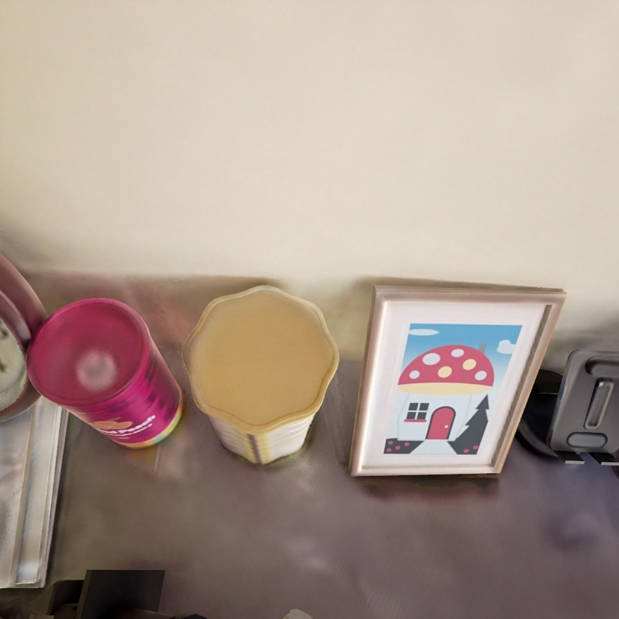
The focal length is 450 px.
Q: Depth of the white rectangular slab at column 42, row 458 from the viewer?
(a) 410.5 cm
(b) 190.0 cm
(c) 87.9 cm
(d) 40.7 cm
A: d
Q: Work out how far the point at column 575, row 455 is from the camera's viewpoint.
(a) 11.2 cm
(b) 80.8 cm
(c) 41.8 cm
(d) 21.7 cm
A: c
Q: In the actual world, the white book at column 54, row 493 is how far from the white rectangular slab at column 42, row 458?
(a) 3.4 cm
(b) 7.1 cm
A: a
Q: How far back from the lens is the point at column 135, row 495?
(a) 13.7 cm
(b) 23.9 cm
(c) 41.9 cm
A: c
Q: Tell me the distance between the camera and the white book at column 54, row 493.
(a) 40.8 cm
(b) 22.8 cm
A: a
Q: how far is it the point at column 182, row 552 to the point at column 395, row 295
(a) 14.6 cm
(b) 29.4 cm
A: b
Q: What's the range from the camera to the point at column 158, row 491?
(a) 42.2 cm
(b) 28.7 cm
(c) 19.5 cm
A: a
